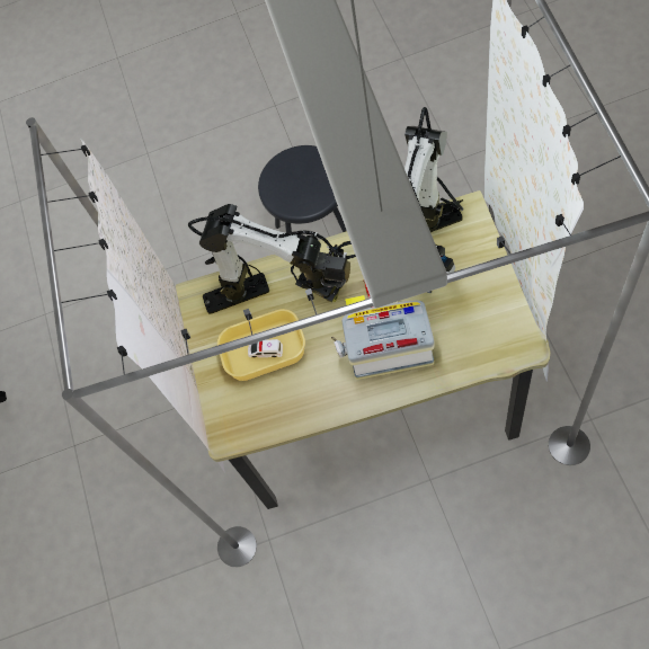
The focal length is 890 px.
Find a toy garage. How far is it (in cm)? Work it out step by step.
Pixel: (385, 346)
Endpoints: (346, 347), (431, 330)
Size in pixels = √((431 - 346)² + (347 - 330)²) = 87 px
Actual size ≈ 23.3 cm
Distance = focal length · actual size / size in pixels = 890 · 23.3 / 87 = 238.4 cm
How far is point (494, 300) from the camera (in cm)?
255.5
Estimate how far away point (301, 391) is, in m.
2.53
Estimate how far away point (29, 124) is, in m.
2.07
